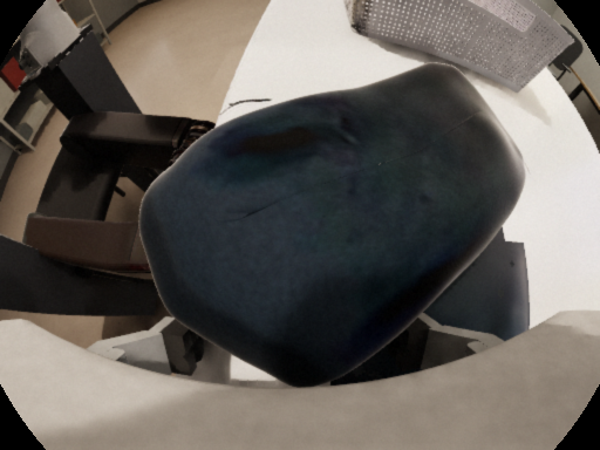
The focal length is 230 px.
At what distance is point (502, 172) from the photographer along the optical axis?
0.227 feet

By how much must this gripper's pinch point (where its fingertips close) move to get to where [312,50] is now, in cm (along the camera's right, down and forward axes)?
(1.3, -20.0, 8.1)

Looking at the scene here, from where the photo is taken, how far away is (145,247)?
0.202 ft

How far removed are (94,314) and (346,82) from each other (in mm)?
765

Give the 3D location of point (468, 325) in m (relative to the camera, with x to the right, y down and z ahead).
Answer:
(0.096, 0.057, 0.101)

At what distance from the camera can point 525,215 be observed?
0.411 ft

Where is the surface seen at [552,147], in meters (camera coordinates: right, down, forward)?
(0.325, -0.100, 0.161)

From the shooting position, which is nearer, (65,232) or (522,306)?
(522,306)

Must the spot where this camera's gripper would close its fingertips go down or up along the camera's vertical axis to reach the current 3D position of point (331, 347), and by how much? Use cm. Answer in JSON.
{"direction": "up", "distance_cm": 1.7}

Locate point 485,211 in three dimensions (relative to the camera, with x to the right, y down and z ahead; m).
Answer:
(0.065, -0.005, 0.064)

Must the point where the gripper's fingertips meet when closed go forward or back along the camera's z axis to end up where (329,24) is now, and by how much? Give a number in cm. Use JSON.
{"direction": "forward", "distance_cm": 10.4}

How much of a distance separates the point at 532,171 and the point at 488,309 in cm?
15.5

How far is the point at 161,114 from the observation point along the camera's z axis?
109.7cm

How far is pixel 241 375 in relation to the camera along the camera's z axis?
9.2 centimetres

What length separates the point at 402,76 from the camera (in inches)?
3.64

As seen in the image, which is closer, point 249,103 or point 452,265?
point 452,265

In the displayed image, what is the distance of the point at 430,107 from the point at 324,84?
95 mm

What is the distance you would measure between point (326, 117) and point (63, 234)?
0.524 m

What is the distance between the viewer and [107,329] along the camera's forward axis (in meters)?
0.728

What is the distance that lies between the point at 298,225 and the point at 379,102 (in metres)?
0.064

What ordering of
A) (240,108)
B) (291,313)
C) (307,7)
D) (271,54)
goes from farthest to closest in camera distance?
(307,7), (271,54), (240,108), (291,313)

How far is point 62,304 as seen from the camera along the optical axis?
1.079ft

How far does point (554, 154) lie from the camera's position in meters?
0.157

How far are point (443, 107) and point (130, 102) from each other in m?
0.793

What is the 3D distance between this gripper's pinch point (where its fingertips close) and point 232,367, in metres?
0.038

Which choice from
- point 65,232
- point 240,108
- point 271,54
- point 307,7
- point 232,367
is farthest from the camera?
point 65,232

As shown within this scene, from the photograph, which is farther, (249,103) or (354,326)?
(249,103)
